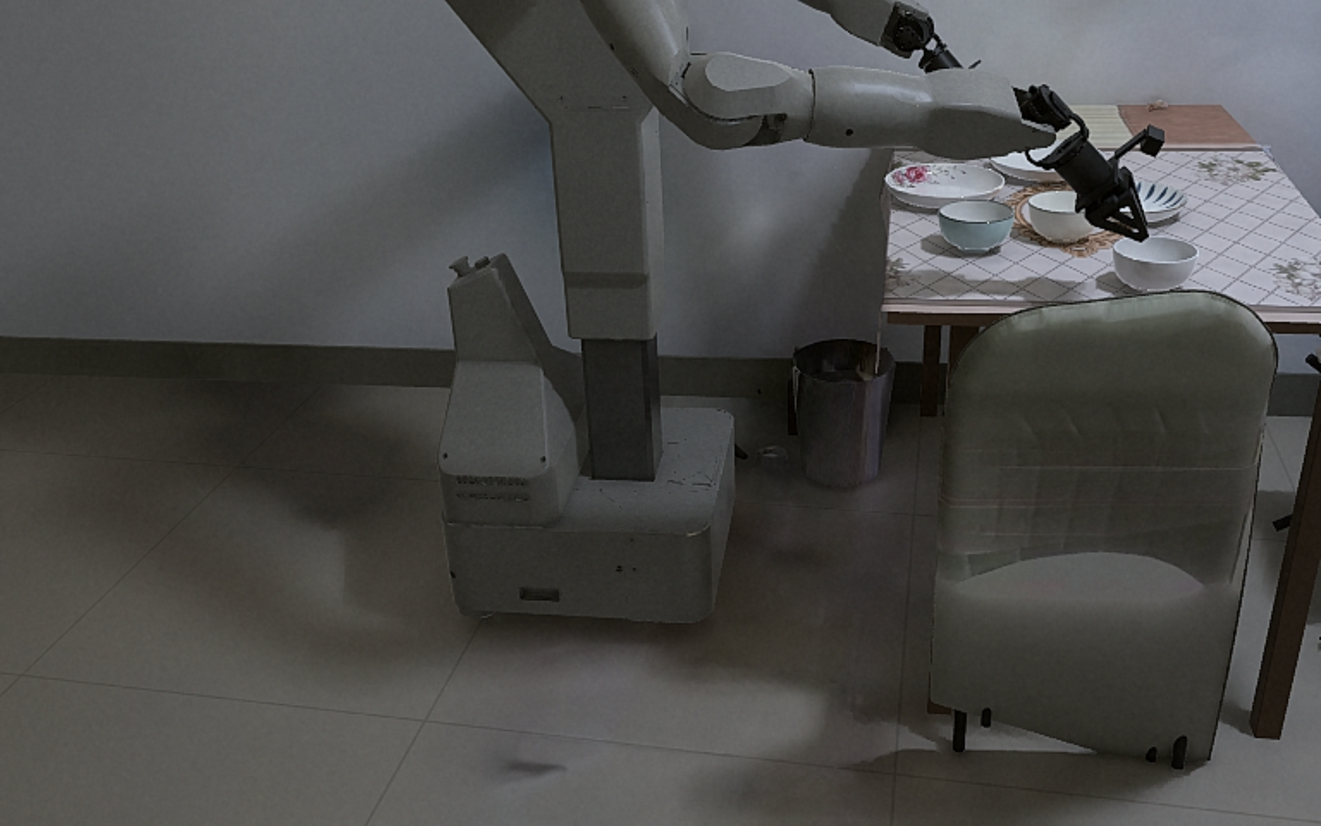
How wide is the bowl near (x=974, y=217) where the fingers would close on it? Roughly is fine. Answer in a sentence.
The width across the bowl near (x=974, y=217) works out to 0.1 metres.
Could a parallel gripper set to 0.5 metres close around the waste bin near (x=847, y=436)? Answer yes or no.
Yes
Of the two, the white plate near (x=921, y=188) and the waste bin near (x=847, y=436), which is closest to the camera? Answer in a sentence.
Of the waste bin near (x=847, y=436) and the white plate near (x=921, y=188), the one nearer the lens is the white plate.
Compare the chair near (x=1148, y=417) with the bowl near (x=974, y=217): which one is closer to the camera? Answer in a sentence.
Between the chair near (x=1148, y=417) and the bowl near (x=974, y=217), the lens is nearest to the chair.
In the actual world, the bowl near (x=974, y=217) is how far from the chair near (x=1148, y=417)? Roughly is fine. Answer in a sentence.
As the crow flies, the bowl near (x=974, y=217) to the chair near (x=1148, y=417) is 0.6 metres.
